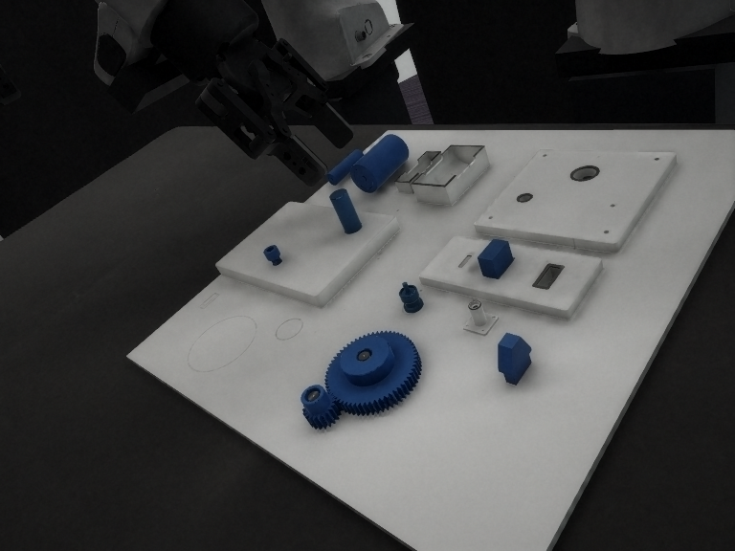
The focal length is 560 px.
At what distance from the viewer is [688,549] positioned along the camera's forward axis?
0.755ft

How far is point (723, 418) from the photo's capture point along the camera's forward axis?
0.874ft

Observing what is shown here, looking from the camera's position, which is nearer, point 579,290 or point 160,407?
point 579,290

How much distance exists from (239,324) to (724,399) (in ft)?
1.116

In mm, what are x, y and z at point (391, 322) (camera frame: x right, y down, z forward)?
(17, 33, 398)

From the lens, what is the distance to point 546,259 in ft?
1.234

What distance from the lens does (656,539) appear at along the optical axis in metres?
0.237

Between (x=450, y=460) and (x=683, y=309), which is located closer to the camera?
(x=450, y=460)

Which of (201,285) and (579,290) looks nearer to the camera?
(579,290)

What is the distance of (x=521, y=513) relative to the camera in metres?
0.260

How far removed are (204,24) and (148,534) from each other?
347 millimetres

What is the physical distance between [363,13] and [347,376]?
28.03 inches

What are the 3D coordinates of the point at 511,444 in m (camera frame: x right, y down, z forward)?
(0.074, 0.087, 0.290)

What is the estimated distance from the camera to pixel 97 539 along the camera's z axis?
0.350 metres

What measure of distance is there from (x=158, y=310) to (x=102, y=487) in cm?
20.0

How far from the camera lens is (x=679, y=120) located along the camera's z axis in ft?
1.878

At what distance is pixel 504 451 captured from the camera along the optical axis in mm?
288
